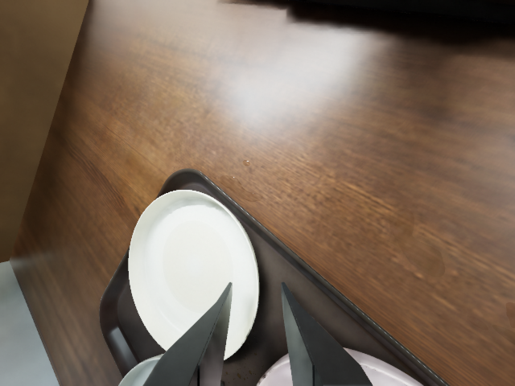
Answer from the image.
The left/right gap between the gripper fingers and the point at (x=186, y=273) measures 9 cm to the left.
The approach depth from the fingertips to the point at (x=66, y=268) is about 18 cm.
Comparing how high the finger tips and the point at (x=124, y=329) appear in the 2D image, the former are higher.
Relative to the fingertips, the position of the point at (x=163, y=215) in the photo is higher.
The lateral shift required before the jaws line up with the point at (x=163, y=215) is 13 cm to the left.
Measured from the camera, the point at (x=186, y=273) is 19 cm away.
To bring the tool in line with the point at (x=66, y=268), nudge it left.
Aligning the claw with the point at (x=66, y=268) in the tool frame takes 39 cm to the left and 6 cm down.
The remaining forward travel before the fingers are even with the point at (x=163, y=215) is 7 cm.
